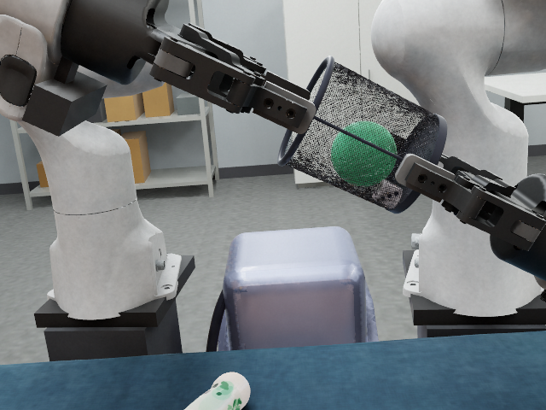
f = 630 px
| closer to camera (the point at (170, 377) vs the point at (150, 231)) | the point at (170, 377) |
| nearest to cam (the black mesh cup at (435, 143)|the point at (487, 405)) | the black mesh cup at (435, 143) |
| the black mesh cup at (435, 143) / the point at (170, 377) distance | 41.1 centimeters |
